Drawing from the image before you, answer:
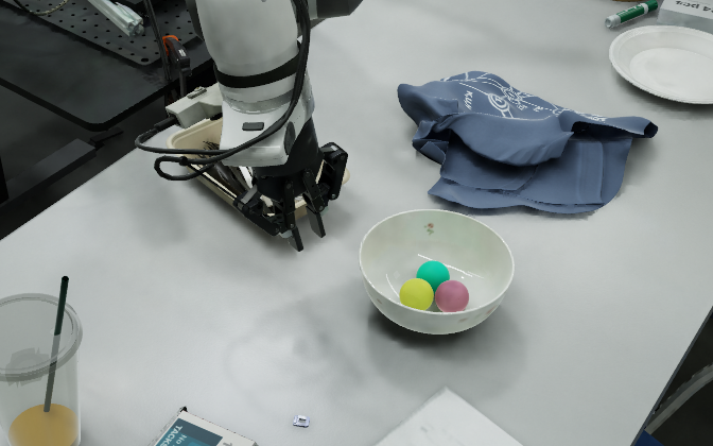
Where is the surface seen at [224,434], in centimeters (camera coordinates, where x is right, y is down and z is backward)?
(-13.3, 21.3, -107.1)

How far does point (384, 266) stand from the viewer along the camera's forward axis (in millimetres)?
1267

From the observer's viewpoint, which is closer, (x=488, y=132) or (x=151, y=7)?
(x=488, y=132)

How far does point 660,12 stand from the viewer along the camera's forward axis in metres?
1.78

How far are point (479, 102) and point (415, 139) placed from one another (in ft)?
0.42

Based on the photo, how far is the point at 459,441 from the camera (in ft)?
3.60

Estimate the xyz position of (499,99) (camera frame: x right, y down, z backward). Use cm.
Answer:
(20.6, -17.8, -153.3)

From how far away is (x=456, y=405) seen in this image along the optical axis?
44.66 inches

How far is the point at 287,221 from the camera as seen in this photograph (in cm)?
115.1

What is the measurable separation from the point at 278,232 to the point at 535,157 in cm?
44.0

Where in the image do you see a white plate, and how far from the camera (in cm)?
[673,59], 170.8 cm

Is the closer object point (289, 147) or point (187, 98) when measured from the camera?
point (289, 147)

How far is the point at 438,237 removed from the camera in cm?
128.8

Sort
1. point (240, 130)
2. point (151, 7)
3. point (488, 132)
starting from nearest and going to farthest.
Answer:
point (240, 130)
point (488, 132)
point (151, 7)

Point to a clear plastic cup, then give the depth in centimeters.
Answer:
(45, 433), 101.7 centimeters

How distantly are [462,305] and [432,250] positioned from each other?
4.14 inches

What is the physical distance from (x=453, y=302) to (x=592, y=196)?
0.32m

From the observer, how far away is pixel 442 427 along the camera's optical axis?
1111 mm

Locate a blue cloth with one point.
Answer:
(514, 165)

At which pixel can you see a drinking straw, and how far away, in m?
[63, 301], 0.945 m

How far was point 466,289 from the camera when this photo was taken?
121.7cm
